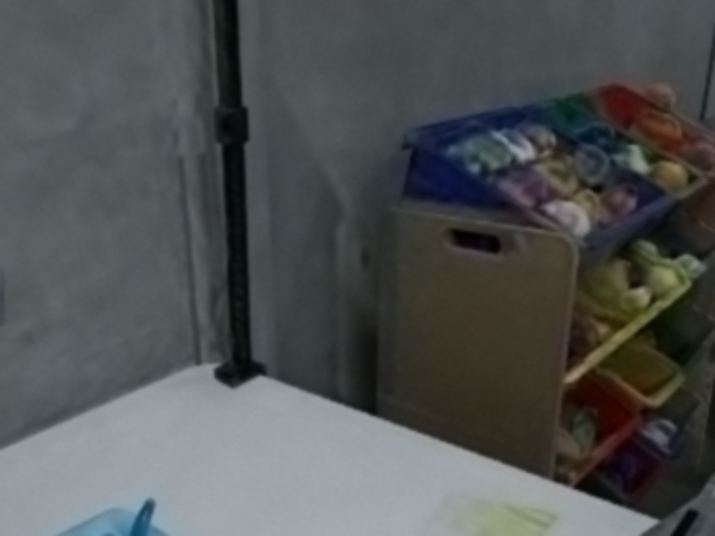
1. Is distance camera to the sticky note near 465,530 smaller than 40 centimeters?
no
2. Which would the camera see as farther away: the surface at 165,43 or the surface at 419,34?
surface at 419,34
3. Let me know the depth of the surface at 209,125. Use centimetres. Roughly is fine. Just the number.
88
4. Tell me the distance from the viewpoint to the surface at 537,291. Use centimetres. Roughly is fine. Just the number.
103
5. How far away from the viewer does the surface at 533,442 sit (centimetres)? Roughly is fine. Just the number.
109
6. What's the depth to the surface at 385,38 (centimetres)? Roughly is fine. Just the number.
132
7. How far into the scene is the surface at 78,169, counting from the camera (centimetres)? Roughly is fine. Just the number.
75
